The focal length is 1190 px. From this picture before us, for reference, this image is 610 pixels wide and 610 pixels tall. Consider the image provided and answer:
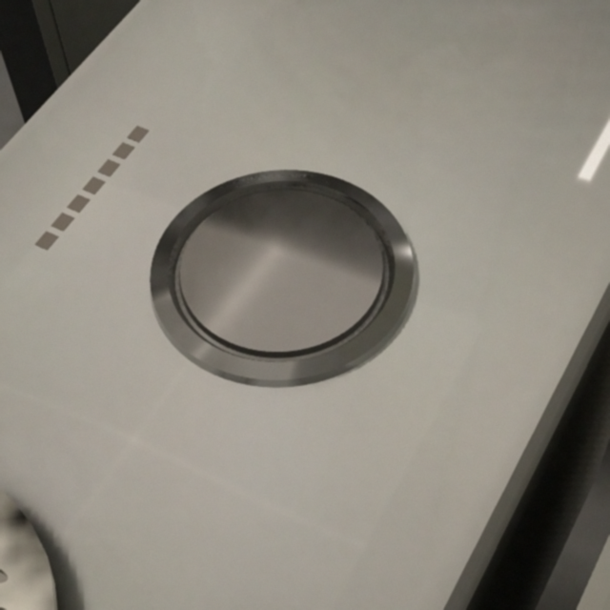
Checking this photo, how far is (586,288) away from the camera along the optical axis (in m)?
0.29

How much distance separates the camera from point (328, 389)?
0.900ft

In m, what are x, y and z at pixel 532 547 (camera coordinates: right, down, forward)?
(0.083, 0.088, 0.431)

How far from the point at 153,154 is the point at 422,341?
0.305 feet

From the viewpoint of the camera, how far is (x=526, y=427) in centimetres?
26.8

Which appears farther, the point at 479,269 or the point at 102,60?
the point at 102,60

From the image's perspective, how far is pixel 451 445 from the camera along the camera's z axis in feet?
0.87

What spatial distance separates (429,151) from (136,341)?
0.09 m

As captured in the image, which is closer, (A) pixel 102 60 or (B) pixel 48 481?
(B) pixel 48 481

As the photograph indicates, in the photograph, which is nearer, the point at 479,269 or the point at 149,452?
the point at 149,452

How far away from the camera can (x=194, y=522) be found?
256 mm

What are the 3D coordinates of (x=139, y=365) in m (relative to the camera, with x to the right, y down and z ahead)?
(-0.039, 0.014, 0.280)

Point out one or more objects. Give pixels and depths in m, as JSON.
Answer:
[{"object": "flush button", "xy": [299, 272], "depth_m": 0.290}]

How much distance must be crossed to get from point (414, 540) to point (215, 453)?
48 millimetres

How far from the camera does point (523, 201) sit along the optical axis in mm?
305

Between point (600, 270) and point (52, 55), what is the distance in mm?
658

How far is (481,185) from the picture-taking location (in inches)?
12.14

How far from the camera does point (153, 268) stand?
29.4 cm
